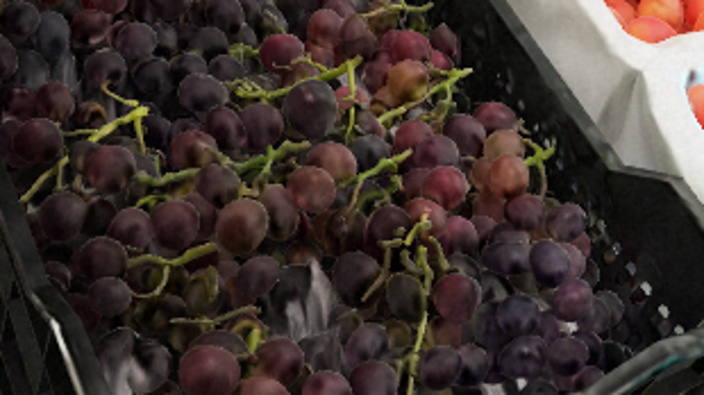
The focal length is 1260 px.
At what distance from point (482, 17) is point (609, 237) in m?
0.181

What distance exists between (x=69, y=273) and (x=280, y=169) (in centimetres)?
13.4

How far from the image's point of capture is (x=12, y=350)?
668 millimetres

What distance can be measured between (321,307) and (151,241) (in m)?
0.105

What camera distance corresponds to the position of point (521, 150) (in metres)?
0.788

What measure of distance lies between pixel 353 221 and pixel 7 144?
0.657 ft

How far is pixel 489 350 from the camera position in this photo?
73.4 cm

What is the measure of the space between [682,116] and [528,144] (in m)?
0.108

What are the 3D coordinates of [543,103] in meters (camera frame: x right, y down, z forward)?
(0.125, -0.062, 0.813)

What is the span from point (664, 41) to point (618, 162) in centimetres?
15.3

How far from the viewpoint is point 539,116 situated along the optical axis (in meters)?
0.819

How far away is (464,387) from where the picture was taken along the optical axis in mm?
704

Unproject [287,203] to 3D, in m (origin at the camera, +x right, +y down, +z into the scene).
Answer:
(-0.036, 0.003, 0.709)

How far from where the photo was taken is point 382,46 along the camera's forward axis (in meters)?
0.856

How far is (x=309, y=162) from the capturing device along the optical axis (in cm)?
73.3

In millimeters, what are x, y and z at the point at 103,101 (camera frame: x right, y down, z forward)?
(-149, -58, 773)

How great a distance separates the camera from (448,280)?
696 millimetres

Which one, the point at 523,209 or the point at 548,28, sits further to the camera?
the point at 548,28

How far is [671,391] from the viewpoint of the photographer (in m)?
0.696
